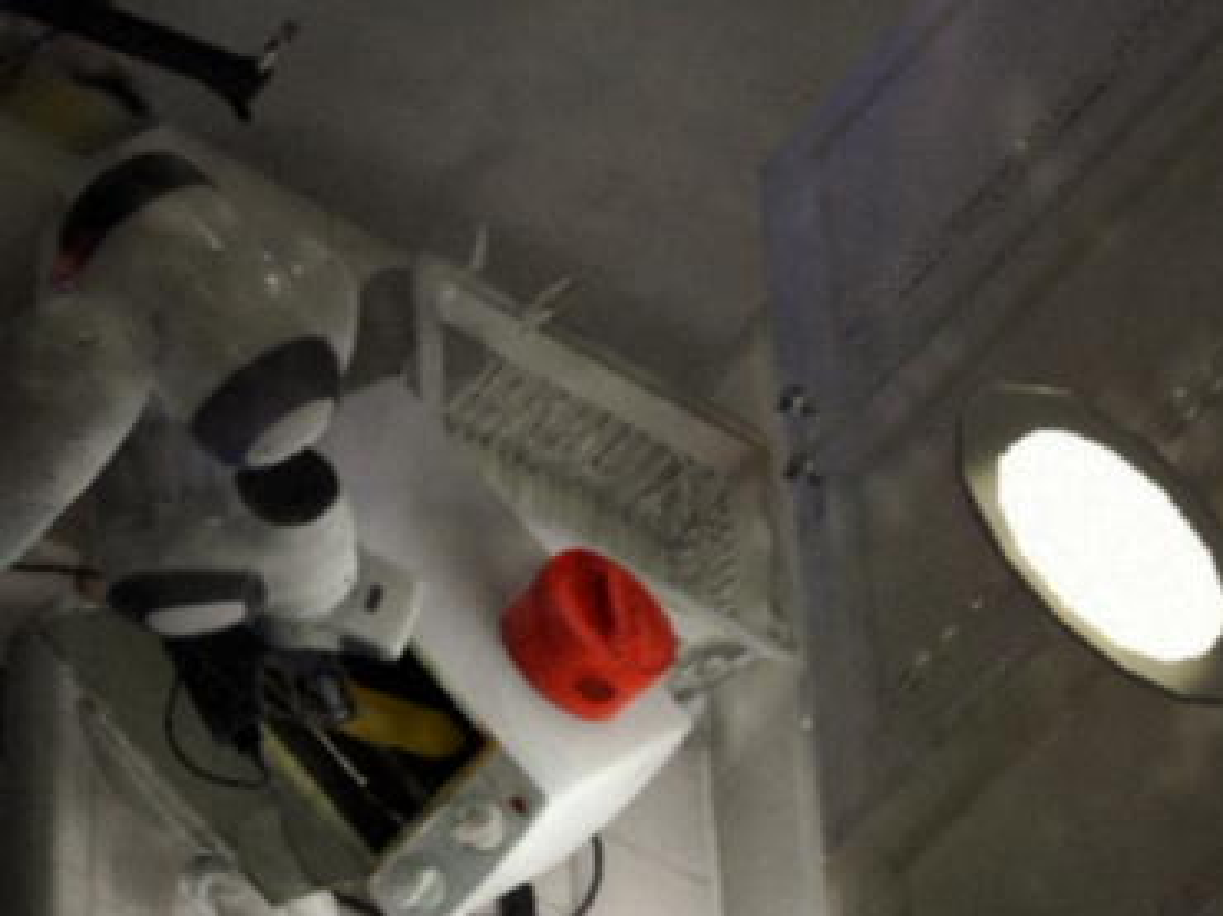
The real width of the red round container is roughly twelve centimetres.
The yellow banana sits four hundred fifty-two centimetres from the camera.
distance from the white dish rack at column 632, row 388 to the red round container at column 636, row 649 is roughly fifty-three centimetres
